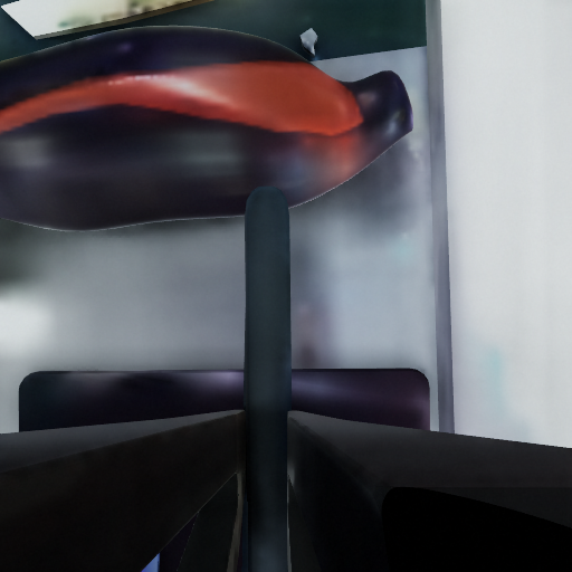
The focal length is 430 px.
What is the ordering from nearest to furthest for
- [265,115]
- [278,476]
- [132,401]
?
[278,476] < [265,115] < [132,401]

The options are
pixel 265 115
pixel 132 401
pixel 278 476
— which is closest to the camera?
pixel 278 476

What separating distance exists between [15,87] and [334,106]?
9.9cm

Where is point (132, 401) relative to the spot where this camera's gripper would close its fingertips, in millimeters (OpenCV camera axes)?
(-53, 11, 70)

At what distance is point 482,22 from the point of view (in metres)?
0.149

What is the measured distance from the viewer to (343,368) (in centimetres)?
16.5

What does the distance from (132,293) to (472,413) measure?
0.132m

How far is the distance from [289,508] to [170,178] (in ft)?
0.327

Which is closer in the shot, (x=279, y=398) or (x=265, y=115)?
(x=279, y=398)

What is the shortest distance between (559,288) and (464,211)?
42 millimetres

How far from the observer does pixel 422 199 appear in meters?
0.165

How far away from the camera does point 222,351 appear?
16.5 centimetres

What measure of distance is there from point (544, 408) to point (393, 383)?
0.051 meters

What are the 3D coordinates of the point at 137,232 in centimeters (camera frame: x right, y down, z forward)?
(-5.7, -2.1, 16.6)

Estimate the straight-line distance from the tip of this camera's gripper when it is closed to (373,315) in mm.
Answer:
87

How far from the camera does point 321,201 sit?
0.542ft

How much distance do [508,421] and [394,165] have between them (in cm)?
10.1

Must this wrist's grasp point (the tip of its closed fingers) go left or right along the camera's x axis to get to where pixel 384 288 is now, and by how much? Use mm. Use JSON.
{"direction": "right", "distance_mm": 42}

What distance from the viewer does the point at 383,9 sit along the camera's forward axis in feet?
0.544

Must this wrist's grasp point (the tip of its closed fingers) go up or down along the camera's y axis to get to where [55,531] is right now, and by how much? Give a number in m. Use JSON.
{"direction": "up", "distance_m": 0.020}

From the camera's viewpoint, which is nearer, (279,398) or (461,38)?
(279,398)

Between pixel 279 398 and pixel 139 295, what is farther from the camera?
pixel 139 295

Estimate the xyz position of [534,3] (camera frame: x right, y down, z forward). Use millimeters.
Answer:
(86, -98, 149)

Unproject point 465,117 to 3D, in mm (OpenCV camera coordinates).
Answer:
(62, -58, 149)

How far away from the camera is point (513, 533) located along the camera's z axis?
0.034 meters

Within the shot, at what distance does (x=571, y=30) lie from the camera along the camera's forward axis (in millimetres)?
149

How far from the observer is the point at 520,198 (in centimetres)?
14.9
